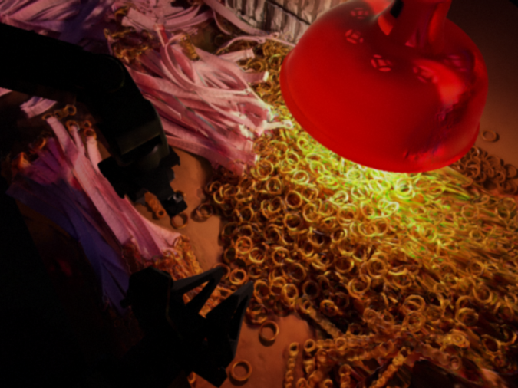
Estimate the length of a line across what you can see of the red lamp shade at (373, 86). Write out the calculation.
Physical size ≈ 25.1 cm
Opposite edges: (280, 86), (488, 86)
Apparent size = 488 - 280 = 208 px
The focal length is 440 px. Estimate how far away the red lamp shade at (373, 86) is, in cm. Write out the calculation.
Distance from the camera = focal length × physical size / apparent size = 440 × 25.1 / 208 = 53.1 cm
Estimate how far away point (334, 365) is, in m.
0.607
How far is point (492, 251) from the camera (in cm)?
67.2
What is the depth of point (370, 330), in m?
0.600
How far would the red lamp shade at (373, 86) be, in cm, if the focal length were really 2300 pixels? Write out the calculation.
Distance from the camera = focal length × physical size / apparent size = 2300 × 25.1 / 208 = 277.5 cm
